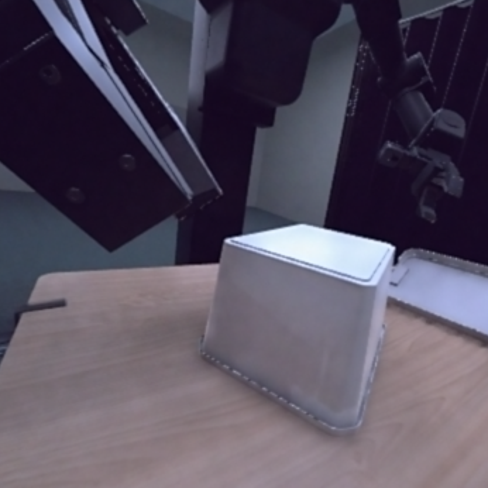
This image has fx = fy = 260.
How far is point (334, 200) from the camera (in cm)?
179.5
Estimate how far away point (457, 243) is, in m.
1.594
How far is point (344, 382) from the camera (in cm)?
20.9
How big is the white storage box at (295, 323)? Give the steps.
Actual span ≈ 20.0 cm
Endpoints: (211, 302), (380, 345)
Span in the image = √((380 − 211)² + (345 − 302)²) = 174 px
